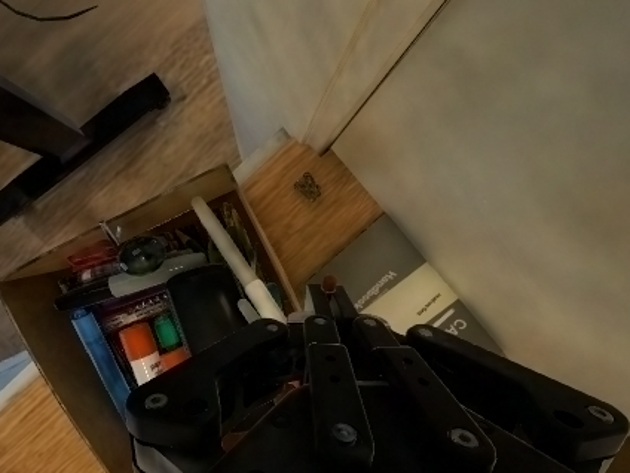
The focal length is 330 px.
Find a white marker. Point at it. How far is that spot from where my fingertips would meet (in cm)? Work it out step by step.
Where the fingertips would meet: at (323, 302), depth ~ 16.9 cm
White marker: at (226, 246), depth ~ 27.7 cm
Ahead = object depth - fingertip depth = 27.7 - 16.9 = 10.8 cm
Right of the fingertips ~ -6.5 cm
Down from the fingertips ~ -4.0 cm
Total distance = sqrt(ahead**2 + right**2 + down**2) = sqrt(10.8**2 + (-6.5)**2 + (-4.0)**2) = 13.2 cm
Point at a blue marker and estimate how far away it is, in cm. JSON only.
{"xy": [103, 362], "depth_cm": 28.7}
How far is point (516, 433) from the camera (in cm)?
9.3
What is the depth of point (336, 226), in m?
0.36
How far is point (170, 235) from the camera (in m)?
0.33
